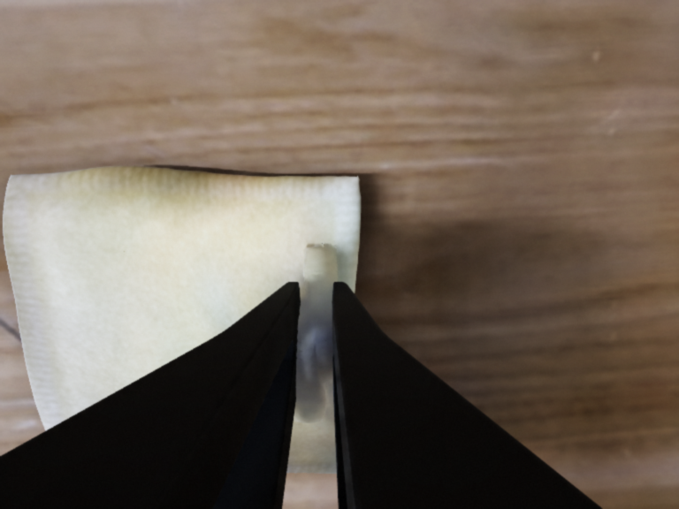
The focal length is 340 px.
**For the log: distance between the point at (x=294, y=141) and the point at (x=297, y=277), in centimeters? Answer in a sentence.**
The distance separating the point at (x=294, y=141) and the point at (x=297, y=277) is roughly 5.2 cm.

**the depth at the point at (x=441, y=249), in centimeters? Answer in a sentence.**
The point at (x=441, y=249) lies at roughly 11.9 cm from the camera.

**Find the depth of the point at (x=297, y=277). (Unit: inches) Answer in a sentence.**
Along the camera's viewing axis, the point at (x=297, y=277) is 3.6 in out.

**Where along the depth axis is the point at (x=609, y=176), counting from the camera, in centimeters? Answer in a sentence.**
The estimated depth of the point at (x=609, y=176) from the camera is 11.8 cm.

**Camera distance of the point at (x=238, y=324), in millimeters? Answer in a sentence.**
Seen from the camera, the point at (x=238, y=324) lies at a depth of 55 mm.

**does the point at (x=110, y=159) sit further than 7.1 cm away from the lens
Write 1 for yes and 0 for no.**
1

